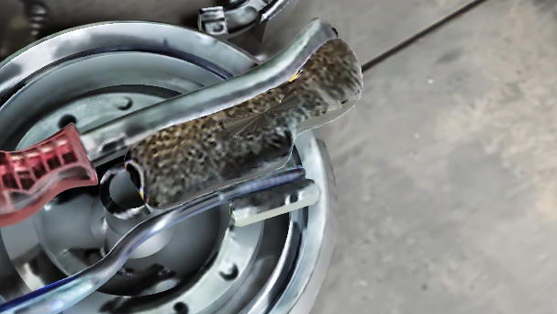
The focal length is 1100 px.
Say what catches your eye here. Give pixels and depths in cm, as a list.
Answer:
- wire brush (212, 156): 48.9 cm
- grey brake shoe (239, 12): 56.2 cm

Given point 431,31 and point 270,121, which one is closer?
point 270,121

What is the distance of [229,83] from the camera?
50.8 cm

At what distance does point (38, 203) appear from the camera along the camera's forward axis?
0.477 metres

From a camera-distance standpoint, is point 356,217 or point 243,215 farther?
point 356,217

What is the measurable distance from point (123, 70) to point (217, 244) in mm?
101

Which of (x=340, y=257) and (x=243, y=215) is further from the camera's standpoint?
(x=340, y=257)

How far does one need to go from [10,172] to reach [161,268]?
0.086 meters

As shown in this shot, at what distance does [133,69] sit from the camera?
542mm

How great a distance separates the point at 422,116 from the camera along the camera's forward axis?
0.568 m

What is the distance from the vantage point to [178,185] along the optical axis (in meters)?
0.481

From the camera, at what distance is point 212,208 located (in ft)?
1.725

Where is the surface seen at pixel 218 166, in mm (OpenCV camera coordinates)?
(-26, 4, 486)

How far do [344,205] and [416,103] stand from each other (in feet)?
0.227

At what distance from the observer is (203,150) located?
19.25 inches

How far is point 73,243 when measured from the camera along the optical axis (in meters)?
0.513

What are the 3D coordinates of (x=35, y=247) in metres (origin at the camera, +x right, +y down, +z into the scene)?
(-0.109, 0.041, 0.490)

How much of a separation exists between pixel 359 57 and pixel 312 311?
0.139 m
